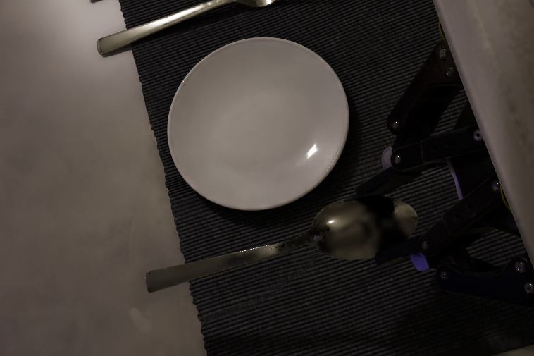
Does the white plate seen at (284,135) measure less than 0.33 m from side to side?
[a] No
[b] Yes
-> [b]
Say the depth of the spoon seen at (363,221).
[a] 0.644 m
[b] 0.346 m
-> [b]
